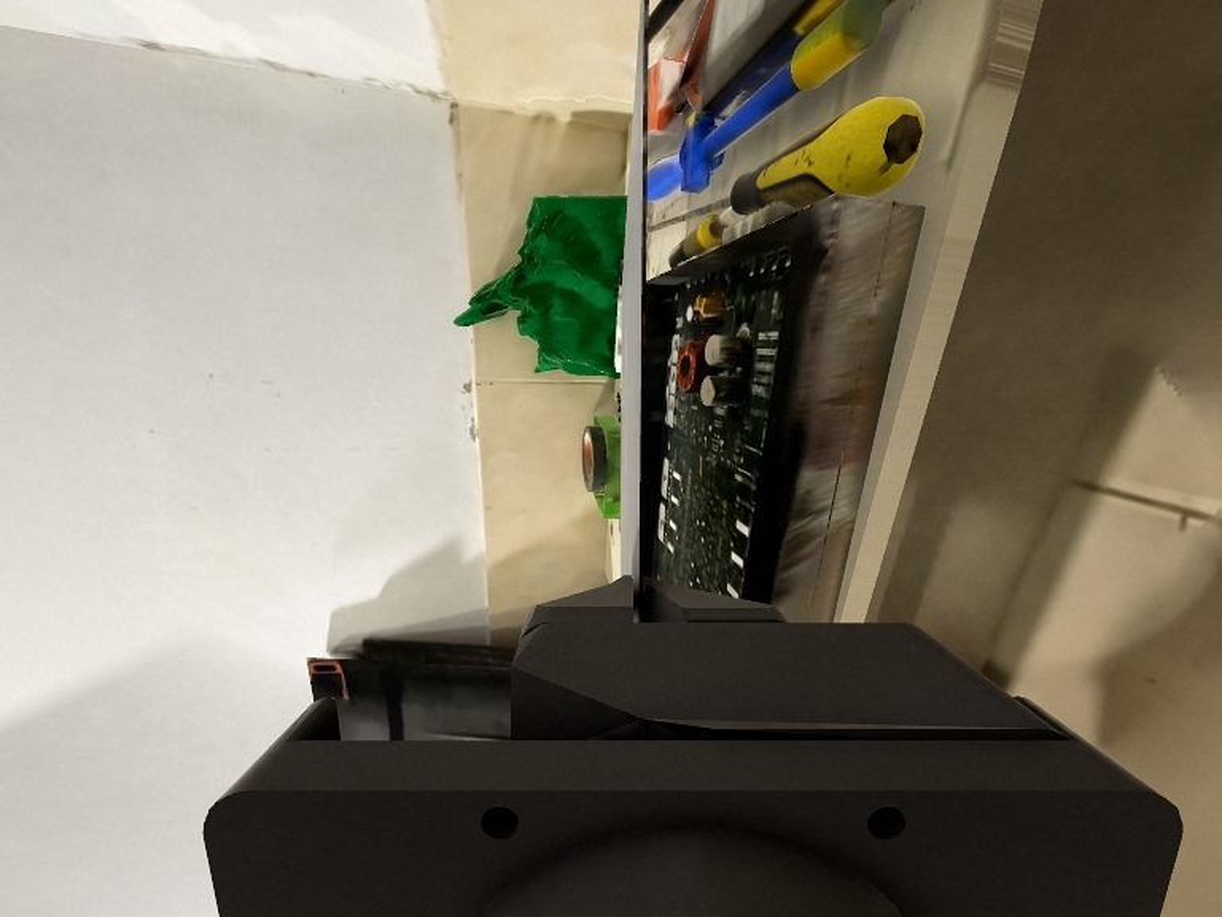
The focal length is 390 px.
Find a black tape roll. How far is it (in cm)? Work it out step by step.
Position in the image: (595, 451)
Opposite edges: (595, 425), (595, 491)
Size in the image = 491 - 425 = 66 px
Physical size ≈ 10.3 cm
Depth = focal length * physical size / size in the image = 390 * 10.3 / 66 = 60.9 cm
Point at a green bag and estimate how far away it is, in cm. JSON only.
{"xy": [575, 333], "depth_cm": 56.9}
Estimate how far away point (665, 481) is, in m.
0.39
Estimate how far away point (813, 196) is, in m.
0.18
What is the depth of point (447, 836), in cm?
4.1
